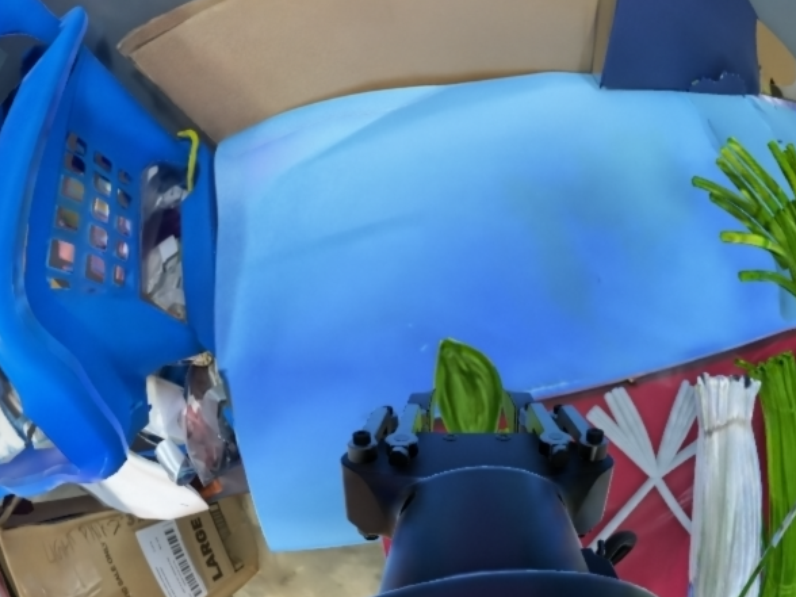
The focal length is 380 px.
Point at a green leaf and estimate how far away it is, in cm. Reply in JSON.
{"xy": [473, 390], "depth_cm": 22.9}
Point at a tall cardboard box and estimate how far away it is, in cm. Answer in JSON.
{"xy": [126, 589], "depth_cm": 31.2}
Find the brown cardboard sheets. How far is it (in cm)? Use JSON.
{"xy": [417, 38], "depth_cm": 27.0}
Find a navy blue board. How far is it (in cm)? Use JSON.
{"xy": [678, 37], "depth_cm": 25.2}
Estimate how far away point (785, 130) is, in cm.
29.7
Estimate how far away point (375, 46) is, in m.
0.27
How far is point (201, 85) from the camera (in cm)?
23.7
